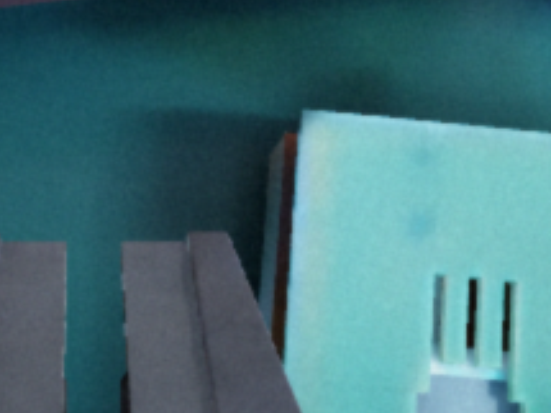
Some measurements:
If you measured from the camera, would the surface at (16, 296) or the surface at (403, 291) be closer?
surface at (16, 296)
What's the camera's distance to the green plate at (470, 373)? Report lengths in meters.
0.237
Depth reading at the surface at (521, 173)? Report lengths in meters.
0.240
